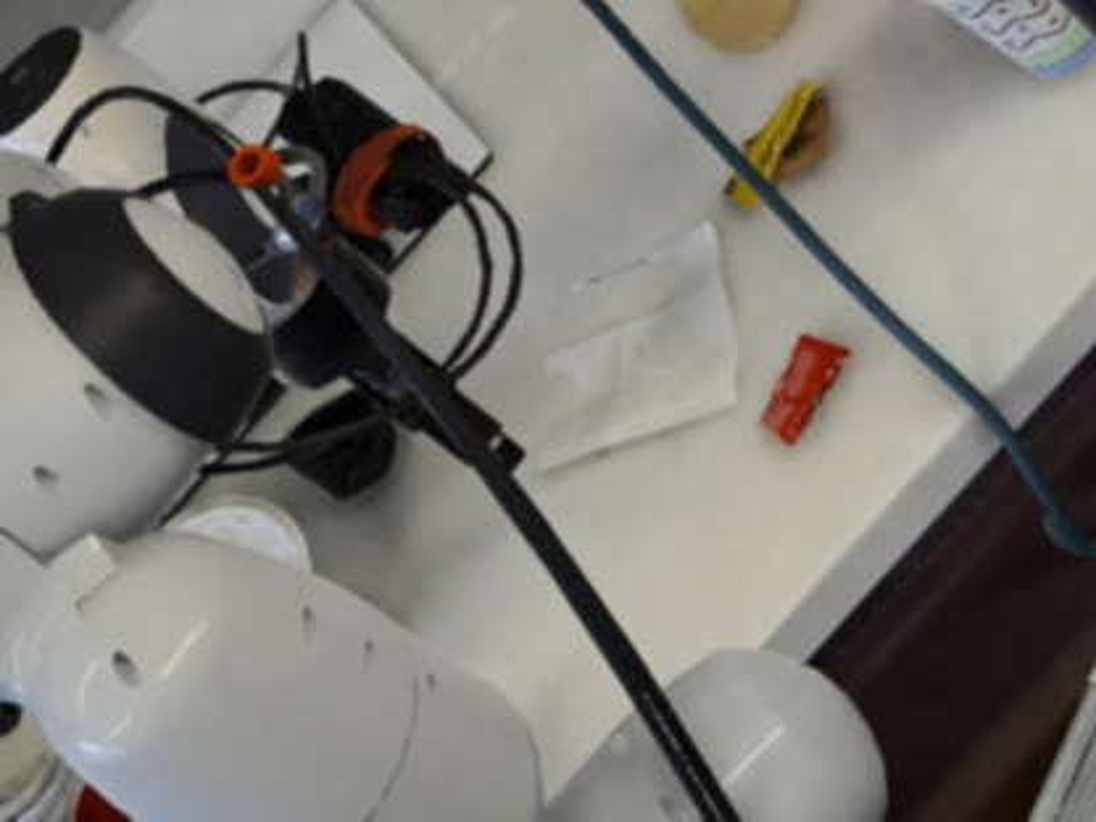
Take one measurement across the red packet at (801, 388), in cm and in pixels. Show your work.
Real span ≈ 5.5 cm
Opposite edges: (777, 433), (826, 342)
Apparent span = sqrt((826 - 777)^2 + (433 - 342)^2) = 103 px
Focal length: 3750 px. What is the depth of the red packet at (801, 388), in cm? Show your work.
Distance = focal length * real span / apparent span = 3750 * 5.5 / 103 = 200.2 cm
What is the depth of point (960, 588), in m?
2.005
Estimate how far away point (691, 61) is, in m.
2.121
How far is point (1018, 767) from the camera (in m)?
2.117
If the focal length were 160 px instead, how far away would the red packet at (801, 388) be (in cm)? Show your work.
Distance = focal length * real span / apparent span = 160 * 5.5 / 103 = 8.5 cm
